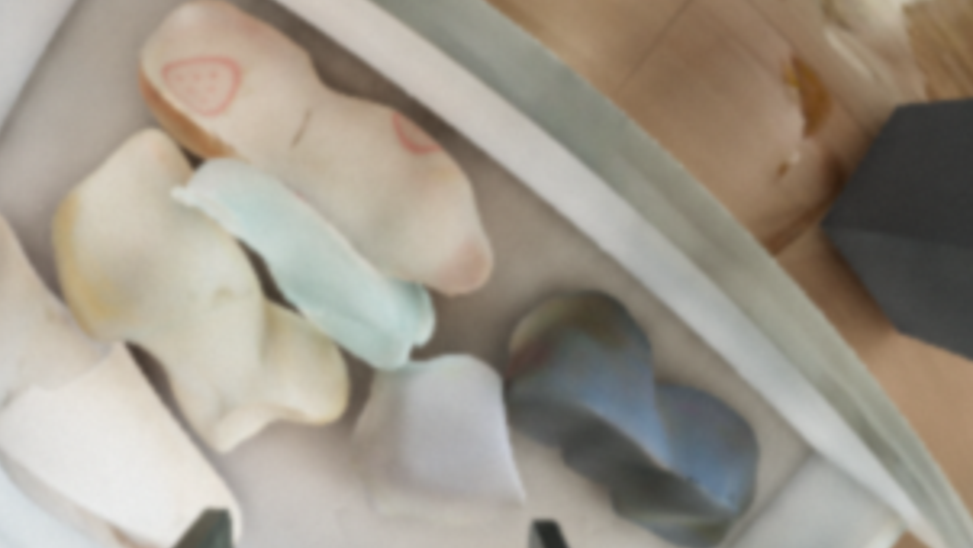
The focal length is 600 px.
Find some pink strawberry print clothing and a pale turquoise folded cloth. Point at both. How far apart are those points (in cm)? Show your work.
Pink strawberry print clothing: at (236, 107), depth ≈ 19.4 cm
Pale turquoise folded cloth: at (352, 317), depth ≈ 19.4 cm
Gap in the image plane ≈ 8.4 cm
Depth gap = 19.4 - 19.4 = 0.0 cm
Total distance = √(gap in the image plane² + depth gap²) = √(8.4² + 0.0²) = 8.4 cm
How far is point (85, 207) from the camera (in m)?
0.207
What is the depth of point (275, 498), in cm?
26.6
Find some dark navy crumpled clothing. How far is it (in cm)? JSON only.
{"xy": [584, 346], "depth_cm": 21.0}
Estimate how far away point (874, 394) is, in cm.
14.5
